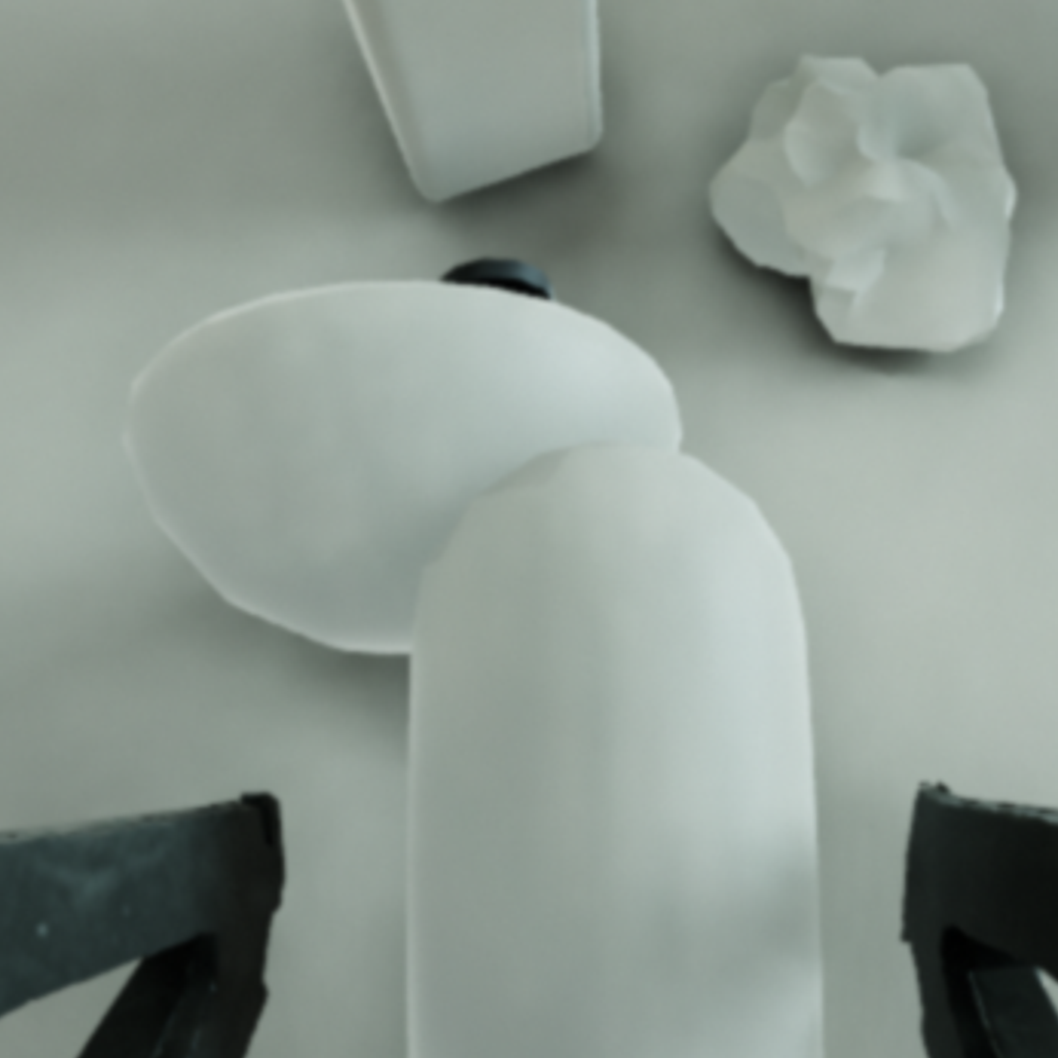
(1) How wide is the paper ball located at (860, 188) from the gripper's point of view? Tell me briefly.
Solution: Approximately 41 mm.
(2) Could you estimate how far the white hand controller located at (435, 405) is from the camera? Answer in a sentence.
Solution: The depth is 70 mm.
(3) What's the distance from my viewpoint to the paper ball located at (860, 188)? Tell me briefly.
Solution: 112 mm, roughly.
